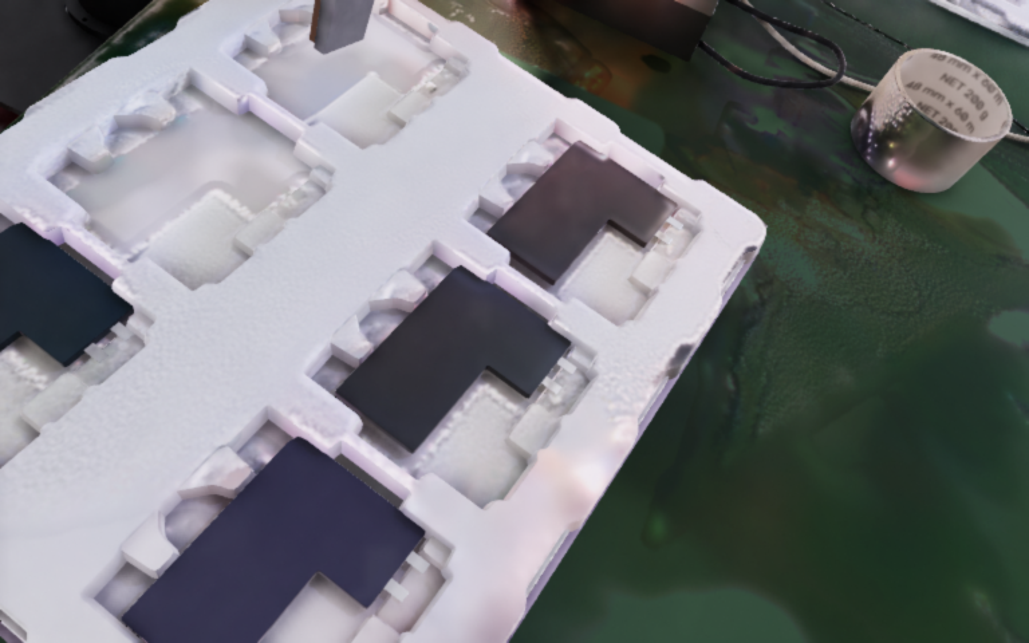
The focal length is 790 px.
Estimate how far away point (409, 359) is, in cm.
31.0
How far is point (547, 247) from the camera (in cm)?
35.2
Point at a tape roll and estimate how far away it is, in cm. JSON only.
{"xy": [935, 131], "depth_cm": 53.2}
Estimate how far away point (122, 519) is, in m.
0.256
